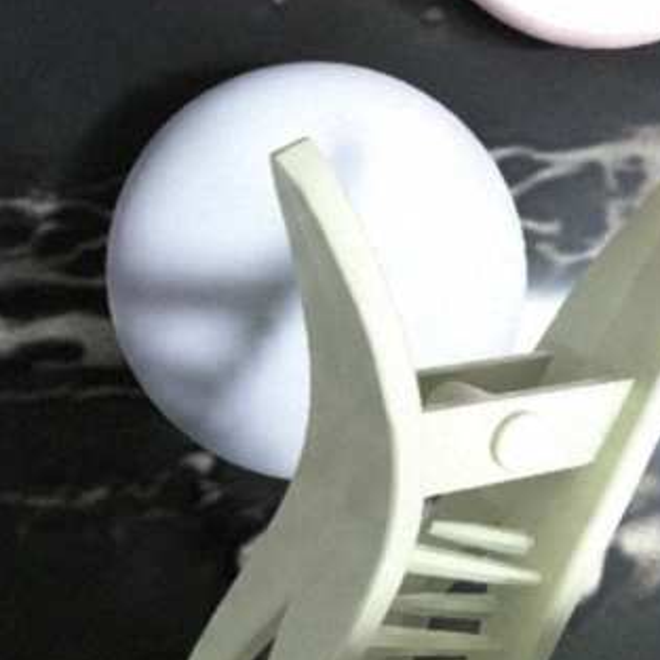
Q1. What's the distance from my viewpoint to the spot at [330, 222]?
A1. 8 centimetres

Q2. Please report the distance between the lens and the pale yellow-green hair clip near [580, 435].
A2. 9 centimetres

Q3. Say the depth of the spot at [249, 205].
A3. 15 centimetres

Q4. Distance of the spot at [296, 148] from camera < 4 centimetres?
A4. no

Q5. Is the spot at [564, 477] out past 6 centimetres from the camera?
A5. yes

